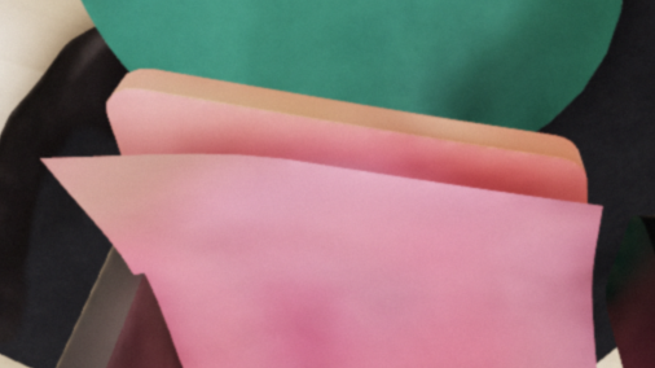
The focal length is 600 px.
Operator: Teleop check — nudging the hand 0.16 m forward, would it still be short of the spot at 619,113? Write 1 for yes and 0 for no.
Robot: 0
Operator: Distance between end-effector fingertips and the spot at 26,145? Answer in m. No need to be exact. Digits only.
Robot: 0.23
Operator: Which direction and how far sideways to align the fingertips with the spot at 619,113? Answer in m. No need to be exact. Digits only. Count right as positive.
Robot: +0.06
